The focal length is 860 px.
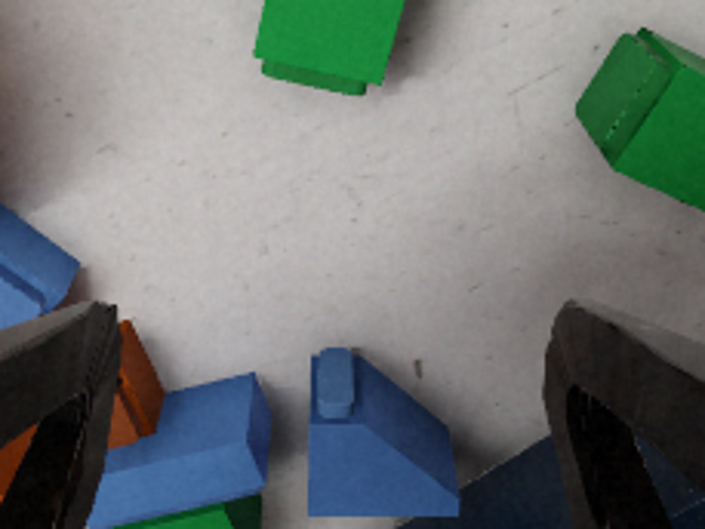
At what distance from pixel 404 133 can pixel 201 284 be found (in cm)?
8.0

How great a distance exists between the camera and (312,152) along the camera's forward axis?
9.79 inches

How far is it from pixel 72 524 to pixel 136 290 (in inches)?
6.68

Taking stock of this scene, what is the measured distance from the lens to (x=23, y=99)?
0.237m

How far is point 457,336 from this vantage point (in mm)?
287

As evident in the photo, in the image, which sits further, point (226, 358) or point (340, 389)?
point (226, 358)

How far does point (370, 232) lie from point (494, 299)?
0.047 m

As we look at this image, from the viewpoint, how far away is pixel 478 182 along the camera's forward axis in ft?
0.839

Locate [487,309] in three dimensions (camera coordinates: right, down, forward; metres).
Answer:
(0.044, 0.014, 0.281)

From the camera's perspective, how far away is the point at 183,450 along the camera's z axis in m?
0.271

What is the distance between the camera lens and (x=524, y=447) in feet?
1.032

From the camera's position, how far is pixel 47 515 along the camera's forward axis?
10.5cm

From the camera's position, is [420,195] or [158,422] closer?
[420,195]

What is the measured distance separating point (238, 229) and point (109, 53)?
6.5 cm

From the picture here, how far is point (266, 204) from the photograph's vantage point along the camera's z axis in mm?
258

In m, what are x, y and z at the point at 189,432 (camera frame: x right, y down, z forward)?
(-0.050, 0.051, 0.277)
